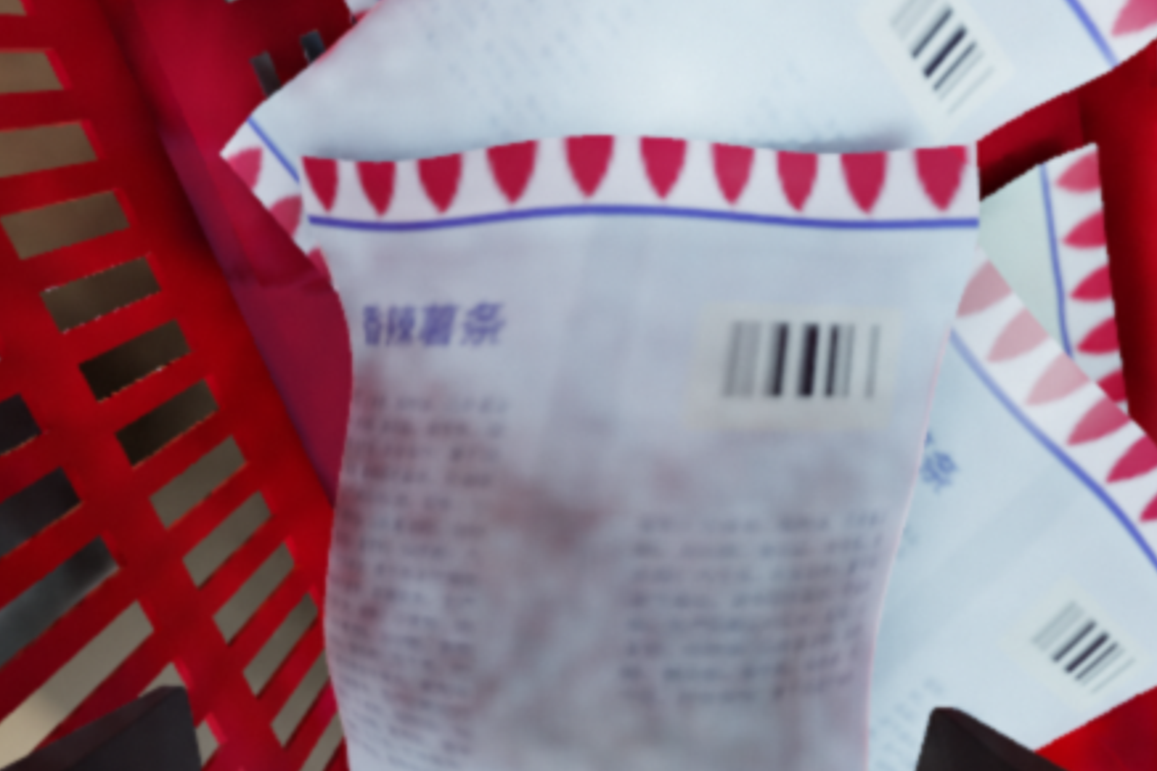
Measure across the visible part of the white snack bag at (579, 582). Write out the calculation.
Actual size ~ 8.6 cm
Edges: (325, 576), (886, 590)
Size in pixels = sqrt((886 - 325)**2 + (590 - 576)**2) = 561 px
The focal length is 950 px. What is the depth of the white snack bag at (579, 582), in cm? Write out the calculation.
Distance from the camera = focal length * actual size / size in pixels = 950 * 8.6 / 561 = 14.6 cm
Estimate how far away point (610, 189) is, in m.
0.146
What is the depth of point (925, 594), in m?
0.169
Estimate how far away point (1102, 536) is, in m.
0.172
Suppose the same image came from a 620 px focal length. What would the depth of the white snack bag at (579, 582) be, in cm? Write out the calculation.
Distance from the camera = focal length * actual size / size in pixels = 620 * 8.6 / 561 = 9.5 cm
